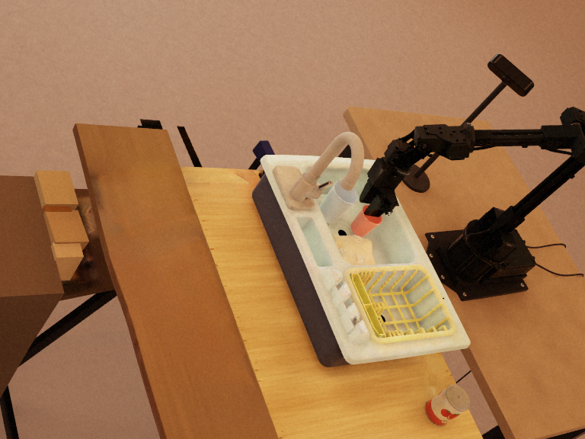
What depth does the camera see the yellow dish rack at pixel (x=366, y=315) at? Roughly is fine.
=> 1.2 meters, roughly.
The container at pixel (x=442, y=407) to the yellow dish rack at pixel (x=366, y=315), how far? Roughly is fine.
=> It's about 0.2 meters.
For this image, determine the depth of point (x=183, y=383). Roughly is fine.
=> Approximately 1.0 meters.
